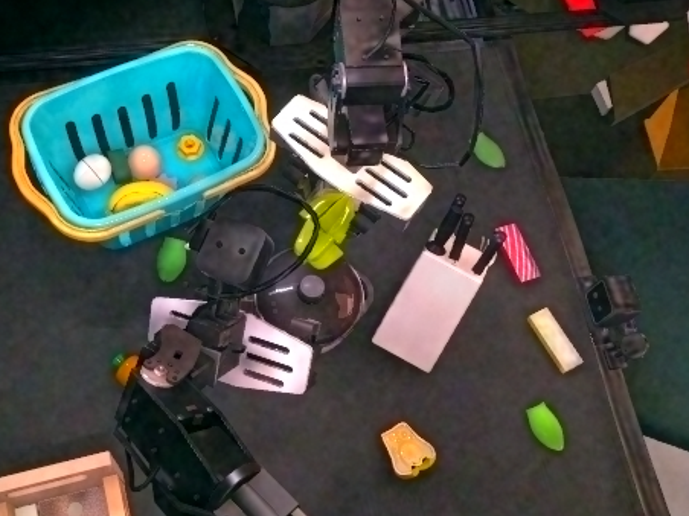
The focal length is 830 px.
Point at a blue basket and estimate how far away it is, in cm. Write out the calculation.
Location: (84, 96)
Opposite edges: (19, 191), (266, 103)
Apparent size = sqrt((266 - 19)**2 + (191 - 103)**2) = 262 px
Real size ~ 28.8 cm
Depth = focal length * real size / apparent size = 830 * 28.8 / 262 = 91.2 cm
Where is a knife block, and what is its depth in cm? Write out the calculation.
Location: (439, 300)
Opposite edges: (402, 283), (461, 317)
Apparent size = sqrt((461 - 402)**2 + (317 - 283)**2) = 68 px
Real size ~ 7.3 cm
Depth = focal length * real size / apparent size = 830 * 7.3 / 68 = 89.1 cm
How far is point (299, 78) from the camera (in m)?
1.11
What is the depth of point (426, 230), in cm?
103.8
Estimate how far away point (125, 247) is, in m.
0.99
